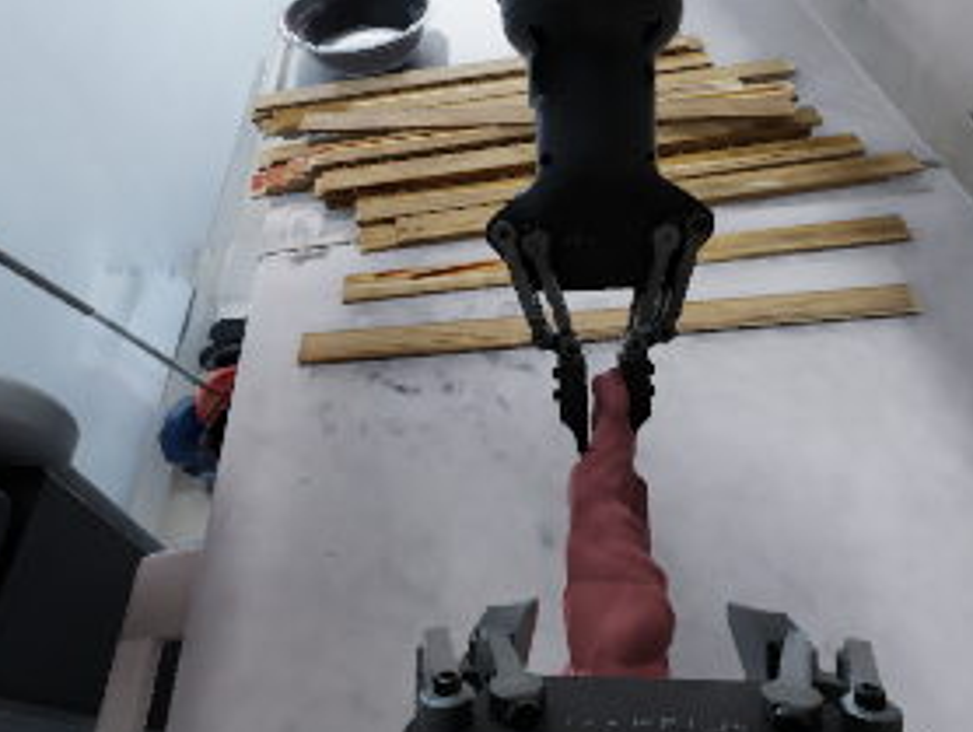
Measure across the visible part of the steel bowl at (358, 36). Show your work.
True span ≈ 17.9 cm
Edge pixels: (276, 24), (422, 24)
Span in the image = 422 - 276 = 146 px
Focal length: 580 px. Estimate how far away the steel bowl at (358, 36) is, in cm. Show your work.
Depth = focal length * true span / span in the image = 580 * 17.9 / 146 = 71.1 cm
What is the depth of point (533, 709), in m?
0.105
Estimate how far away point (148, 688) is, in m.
0.367
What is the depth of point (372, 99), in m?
0.660
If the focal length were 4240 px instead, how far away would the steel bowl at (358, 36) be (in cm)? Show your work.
Depth = focal length * true span / span in the image = 4240 * 17.9 / 146 = 519.8 cm
